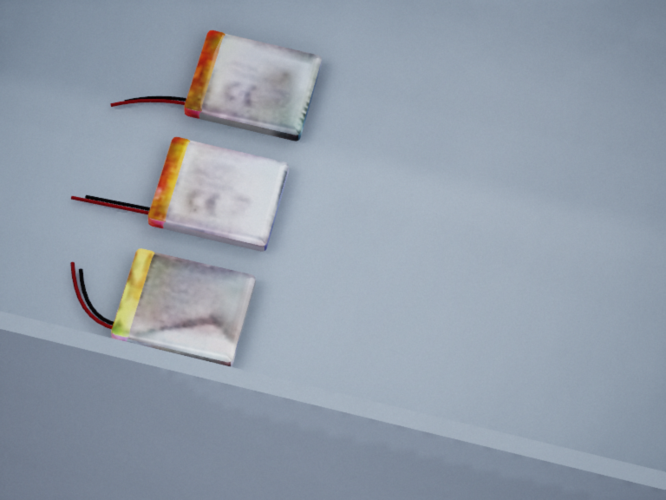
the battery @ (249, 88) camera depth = 0.595 m
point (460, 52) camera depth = 0.606 m
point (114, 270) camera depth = 0.577 m
